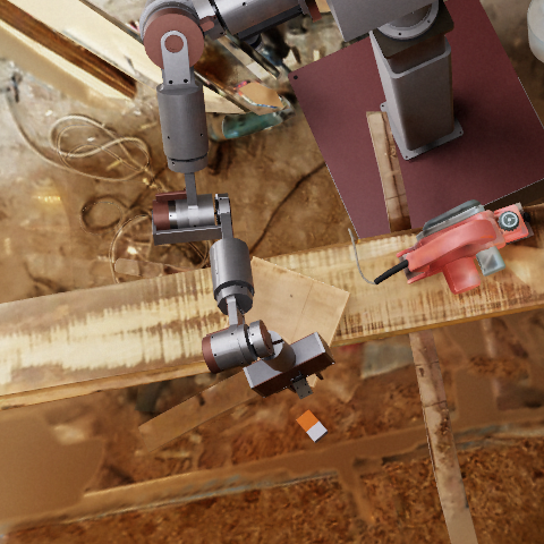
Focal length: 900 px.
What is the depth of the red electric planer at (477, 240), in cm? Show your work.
Actual size ≈ 27.9 cm
Edge pixels: (405, 277), (529, 215)
Size in the image = √((529 − 405)² + (277 − 215)²) = 139 px
Depth = focal length × actual size / size in the image = 900 × 27.9 / 139 = 180.6 cm
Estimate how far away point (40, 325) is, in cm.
191.9
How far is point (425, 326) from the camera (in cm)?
184.5
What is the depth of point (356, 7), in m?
1.50
